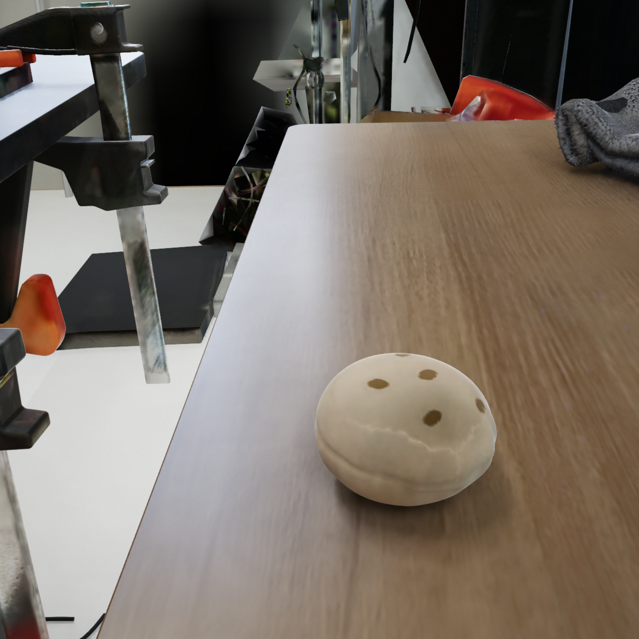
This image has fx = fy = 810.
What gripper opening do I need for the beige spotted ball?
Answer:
47 mm
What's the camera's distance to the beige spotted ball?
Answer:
202 mm
